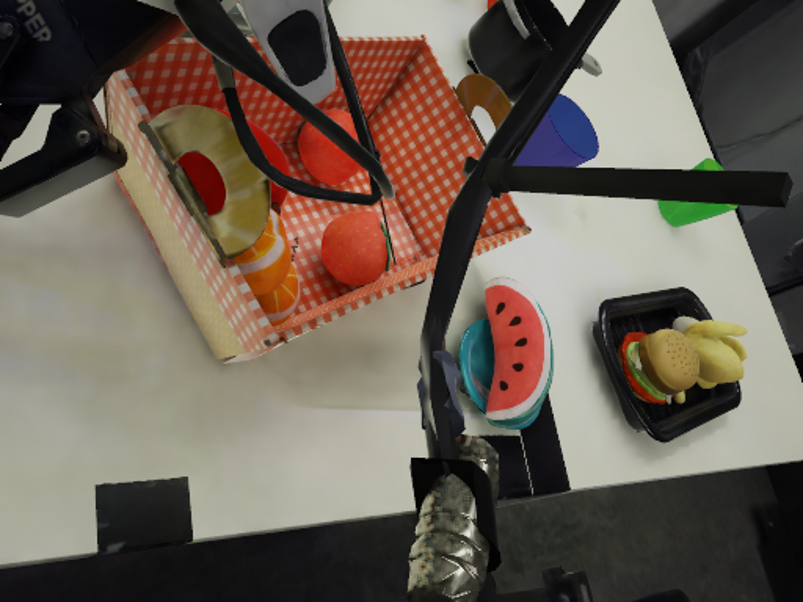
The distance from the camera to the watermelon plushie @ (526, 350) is 0.528 metres.
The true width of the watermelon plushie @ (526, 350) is 0.048 metres.
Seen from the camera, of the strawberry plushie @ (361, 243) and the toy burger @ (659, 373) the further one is the toy burger.
